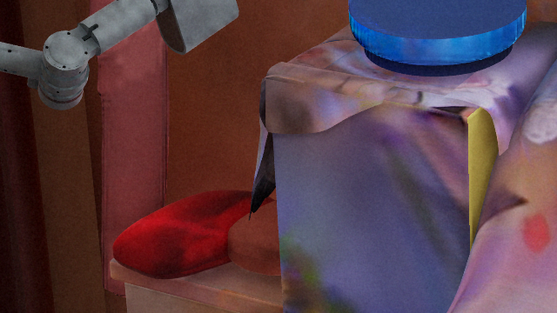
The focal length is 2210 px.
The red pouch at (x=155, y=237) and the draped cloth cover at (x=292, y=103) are 38 cm apart.
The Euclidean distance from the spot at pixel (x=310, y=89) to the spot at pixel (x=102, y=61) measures 43 cm.
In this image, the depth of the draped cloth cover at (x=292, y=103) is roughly 251 cm.
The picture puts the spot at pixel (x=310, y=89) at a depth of 249 cm.
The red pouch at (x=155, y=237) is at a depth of 280 cm.
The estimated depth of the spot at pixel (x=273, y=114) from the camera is 252 cm.
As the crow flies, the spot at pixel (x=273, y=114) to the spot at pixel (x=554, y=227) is 36 cm.
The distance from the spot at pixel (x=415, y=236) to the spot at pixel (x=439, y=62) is 20 cm.
